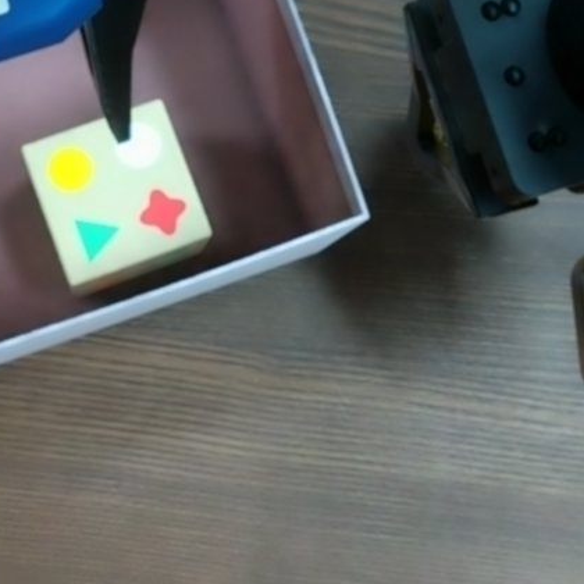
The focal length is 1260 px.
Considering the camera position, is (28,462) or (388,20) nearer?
(28,462)

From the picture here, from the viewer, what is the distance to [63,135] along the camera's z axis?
41.2cm

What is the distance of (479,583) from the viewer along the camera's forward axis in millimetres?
473

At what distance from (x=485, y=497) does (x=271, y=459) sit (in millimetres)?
81

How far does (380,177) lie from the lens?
481 millimetres

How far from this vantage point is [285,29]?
15.78 inches

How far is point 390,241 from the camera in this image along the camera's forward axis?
0.479m

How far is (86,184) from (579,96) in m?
0.162

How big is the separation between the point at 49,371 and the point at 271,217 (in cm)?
9.9

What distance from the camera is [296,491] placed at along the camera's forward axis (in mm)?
466

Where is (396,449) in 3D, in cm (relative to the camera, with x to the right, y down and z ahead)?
(3.8, 5.8, 47.3)

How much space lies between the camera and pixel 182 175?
0.417 metres

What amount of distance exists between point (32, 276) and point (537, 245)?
19.1 cm

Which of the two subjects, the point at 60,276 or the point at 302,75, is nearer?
the point at 302,75

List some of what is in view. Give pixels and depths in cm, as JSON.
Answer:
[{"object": "cream toy cube", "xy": [111, 214], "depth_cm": 41.3}]

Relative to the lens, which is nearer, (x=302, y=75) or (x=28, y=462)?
(x=302, y=75)

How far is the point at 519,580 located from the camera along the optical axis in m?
0.475

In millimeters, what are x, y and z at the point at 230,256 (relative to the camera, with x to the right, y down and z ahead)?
(-23, -13, 467)
